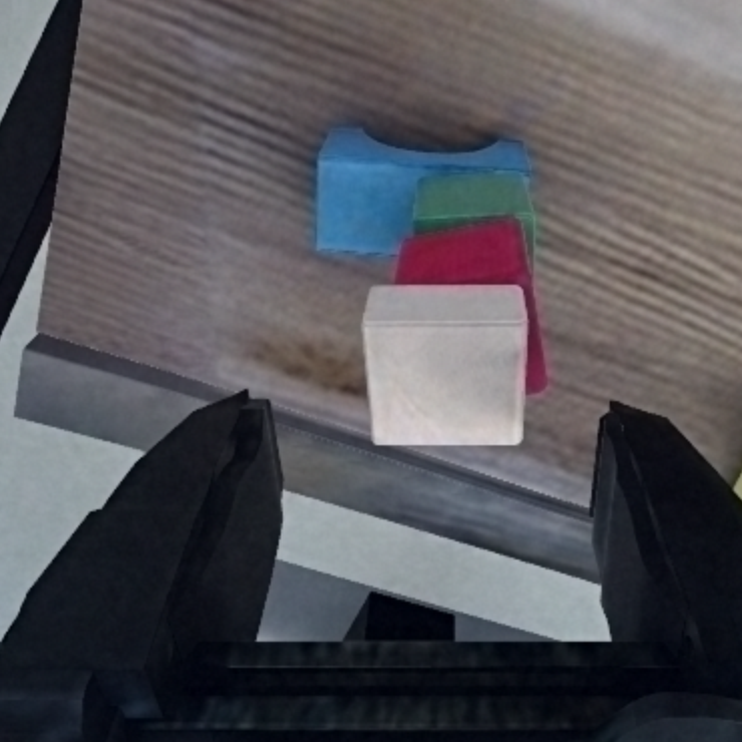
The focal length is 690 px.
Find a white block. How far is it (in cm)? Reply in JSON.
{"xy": [416, 380], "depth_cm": 13.1}
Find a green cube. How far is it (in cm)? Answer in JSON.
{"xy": [458, 191], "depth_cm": 17.7}
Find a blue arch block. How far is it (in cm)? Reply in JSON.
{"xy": [349, 201], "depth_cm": 19.4}
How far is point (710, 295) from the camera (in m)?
0.239
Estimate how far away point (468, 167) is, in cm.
18.9
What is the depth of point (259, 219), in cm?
23.0
